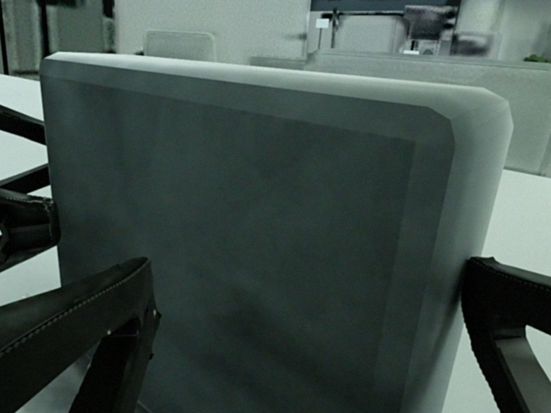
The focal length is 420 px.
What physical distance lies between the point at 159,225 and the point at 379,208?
71 mm

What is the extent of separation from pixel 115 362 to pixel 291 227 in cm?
4.4

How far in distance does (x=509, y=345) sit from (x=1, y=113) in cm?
19.2

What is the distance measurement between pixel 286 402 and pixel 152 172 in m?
0.072

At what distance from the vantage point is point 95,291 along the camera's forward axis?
0.210 ft

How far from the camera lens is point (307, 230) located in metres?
0.092

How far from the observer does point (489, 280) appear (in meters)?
0.085

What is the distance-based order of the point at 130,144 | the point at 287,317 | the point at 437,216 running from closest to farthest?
the point at 437,216 < the point at 287,317 < the point at 130,144

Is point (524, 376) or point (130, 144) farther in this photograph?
point (130, 144)

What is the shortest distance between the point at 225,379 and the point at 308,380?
0.103ft

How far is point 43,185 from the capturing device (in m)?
0.184

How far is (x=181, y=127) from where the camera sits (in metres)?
0.109

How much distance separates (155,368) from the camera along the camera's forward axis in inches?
5.75

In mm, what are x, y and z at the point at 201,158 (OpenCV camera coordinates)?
(-19, -12, 107)

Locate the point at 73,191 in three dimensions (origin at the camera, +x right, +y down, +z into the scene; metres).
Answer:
(-0.075, -0.005, 0.154)

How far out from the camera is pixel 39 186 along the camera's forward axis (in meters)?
0.184

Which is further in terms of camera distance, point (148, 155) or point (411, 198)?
point (148, 155)

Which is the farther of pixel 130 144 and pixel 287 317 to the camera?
pixel 130 144

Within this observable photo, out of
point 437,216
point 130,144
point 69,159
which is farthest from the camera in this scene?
point 69,159

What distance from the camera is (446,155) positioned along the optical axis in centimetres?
7.2

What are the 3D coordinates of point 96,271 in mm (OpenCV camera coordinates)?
(-67, 24, 157)

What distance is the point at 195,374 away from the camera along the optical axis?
13.1 centimetres

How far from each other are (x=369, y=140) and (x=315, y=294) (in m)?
0.037
